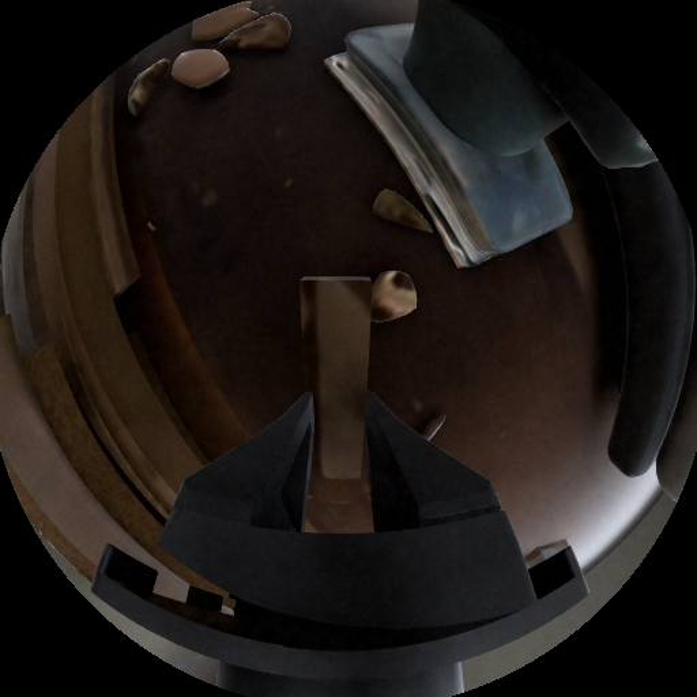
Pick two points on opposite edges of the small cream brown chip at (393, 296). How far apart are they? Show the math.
Physical size ≈ 2.6 cm
Endpoints: (393, 271), (393, 319)
Size in the image = 319 − 271 = 48 px
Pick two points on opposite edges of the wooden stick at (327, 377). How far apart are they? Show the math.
Physical size ≈ 2.7 cm
Endpoints: (304, 377), (367, 377)
Size in the image = 367 − 304 = 63 px
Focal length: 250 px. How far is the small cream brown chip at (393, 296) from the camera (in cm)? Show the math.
Depth = focal length × physical size ÷ size in the image = 250 × 2.6 ÷ 48 = 13.5 cm
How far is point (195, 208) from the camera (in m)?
0.121
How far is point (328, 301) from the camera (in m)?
0.094
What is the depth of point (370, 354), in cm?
15.4
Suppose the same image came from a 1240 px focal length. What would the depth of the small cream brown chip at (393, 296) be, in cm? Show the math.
Depth = focal length × physical size ÷ size in the image = 1240 × 2.6 ÷ 48 = 67.2 cm
